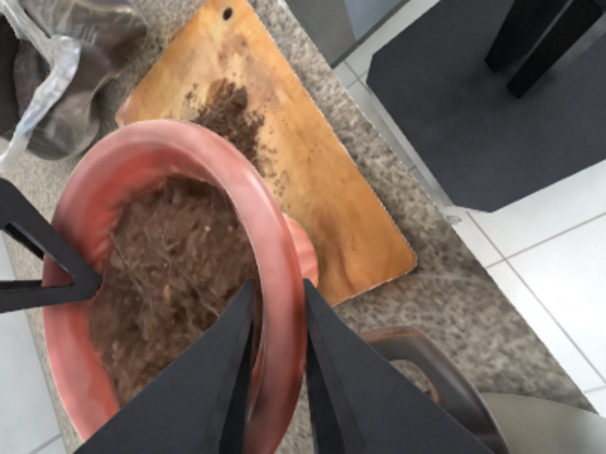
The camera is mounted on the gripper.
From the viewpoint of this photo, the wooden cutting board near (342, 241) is 8.7 in away.
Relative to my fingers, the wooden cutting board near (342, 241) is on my right.
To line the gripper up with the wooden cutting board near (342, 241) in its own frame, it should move 2.1 in to the right and 1.8 in down.
